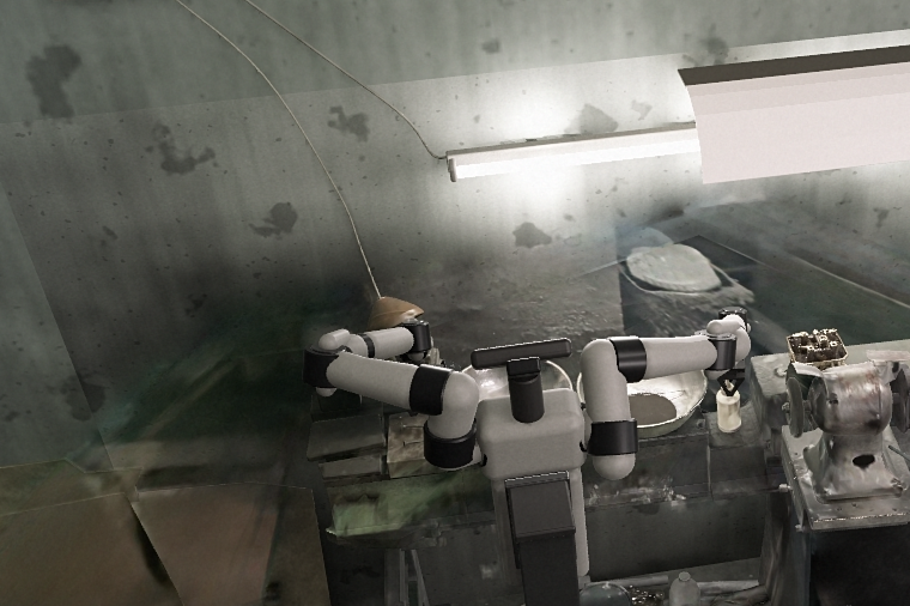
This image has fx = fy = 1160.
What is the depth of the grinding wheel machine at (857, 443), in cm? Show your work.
Physical span ≈ 30.3 cm
Opposite edges: (850, 365), (862, 500)
Span in the image = √((862 - 850)² + (500 - 365)²) = 136 px
Distance = focal length · physical span / span in the image = 1160 · 30.3 / 136 = 258.4 cm
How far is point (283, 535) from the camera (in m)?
3.129
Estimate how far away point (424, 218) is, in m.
2.730
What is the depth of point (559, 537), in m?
2.044
